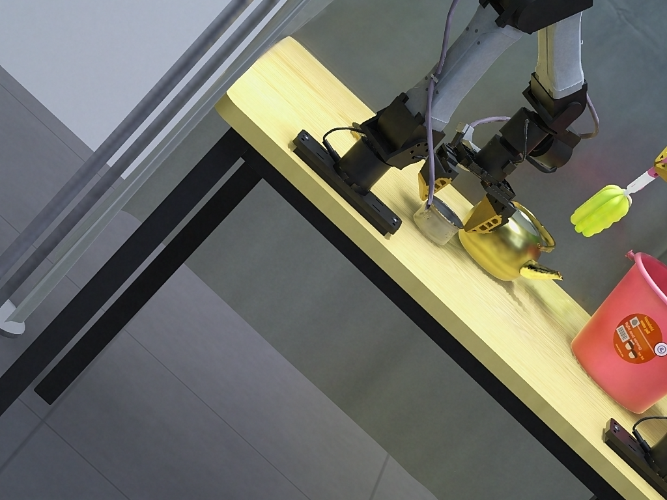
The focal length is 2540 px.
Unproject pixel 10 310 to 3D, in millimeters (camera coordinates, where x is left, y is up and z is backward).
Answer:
(569, -107, -4483)

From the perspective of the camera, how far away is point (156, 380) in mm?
4760

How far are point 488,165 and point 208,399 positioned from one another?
124.3cm

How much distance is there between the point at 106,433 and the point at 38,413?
7.02 inches

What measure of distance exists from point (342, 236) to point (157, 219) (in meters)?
0.275

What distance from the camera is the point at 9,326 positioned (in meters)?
4.427

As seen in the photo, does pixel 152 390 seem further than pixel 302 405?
No

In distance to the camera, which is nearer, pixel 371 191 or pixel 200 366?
pixel 371 191

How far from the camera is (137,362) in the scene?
476.1 centimetres

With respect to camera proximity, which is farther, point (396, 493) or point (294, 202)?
point (396, 493)

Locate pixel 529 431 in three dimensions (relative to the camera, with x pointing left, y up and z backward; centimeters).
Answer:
(-28.6, -26.4, -370.9)

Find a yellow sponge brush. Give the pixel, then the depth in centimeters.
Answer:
(617, 205), 395.7 centimeters

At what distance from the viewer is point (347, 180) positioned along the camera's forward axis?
3664mm

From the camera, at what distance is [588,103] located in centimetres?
378.9

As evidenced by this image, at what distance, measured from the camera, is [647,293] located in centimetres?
387.3

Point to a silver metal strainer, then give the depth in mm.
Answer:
(438,226), 3833 mm

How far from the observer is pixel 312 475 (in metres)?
4.974

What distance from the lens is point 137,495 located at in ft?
14.138

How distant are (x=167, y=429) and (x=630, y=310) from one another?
108.0 centimetres
